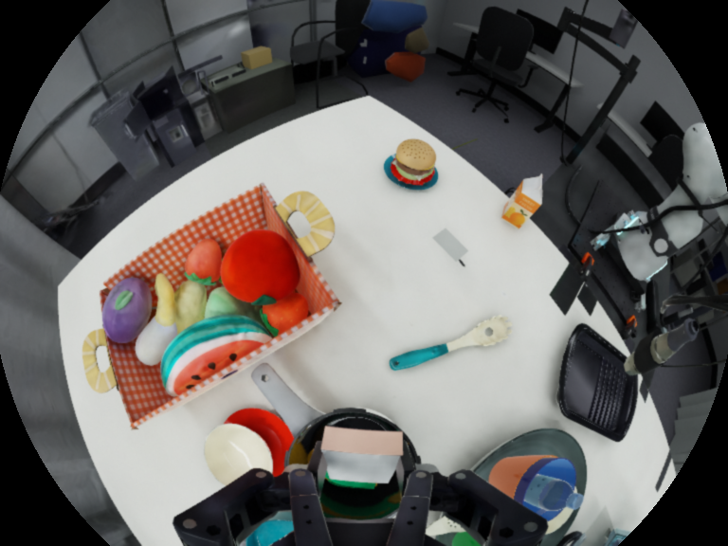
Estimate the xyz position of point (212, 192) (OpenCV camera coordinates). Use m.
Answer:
(-0.270, -0.143, 0.389)

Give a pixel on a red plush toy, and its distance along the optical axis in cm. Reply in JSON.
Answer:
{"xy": [270, 263], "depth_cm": 23.0}

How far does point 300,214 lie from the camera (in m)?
0.38

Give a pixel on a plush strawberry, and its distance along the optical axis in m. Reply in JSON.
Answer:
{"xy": [203, 262], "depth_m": 0.248}

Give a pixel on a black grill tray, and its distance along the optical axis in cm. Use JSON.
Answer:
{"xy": [609, 397], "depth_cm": 26.5}

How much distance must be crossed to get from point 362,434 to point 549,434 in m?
0.30

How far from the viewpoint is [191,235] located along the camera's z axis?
10.00 inches

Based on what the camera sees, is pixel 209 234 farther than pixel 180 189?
No

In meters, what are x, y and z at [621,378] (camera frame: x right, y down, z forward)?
(0.488, 0.200, 0.280)

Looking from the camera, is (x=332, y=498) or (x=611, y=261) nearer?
(x=332, y=498)

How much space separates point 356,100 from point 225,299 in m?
0.56

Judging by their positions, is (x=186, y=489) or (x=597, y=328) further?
(x=597, y=328)

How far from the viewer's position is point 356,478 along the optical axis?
0.15 m

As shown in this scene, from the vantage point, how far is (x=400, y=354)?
29.9cm

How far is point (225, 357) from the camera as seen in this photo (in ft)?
0.68

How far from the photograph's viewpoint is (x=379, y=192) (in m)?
0.40

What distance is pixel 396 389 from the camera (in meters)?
0.28

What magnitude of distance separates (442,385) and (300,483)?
0.780 feet

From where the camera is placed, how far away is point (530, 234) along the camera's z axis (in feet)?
1.30

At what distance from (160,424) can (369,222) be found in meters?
0.42
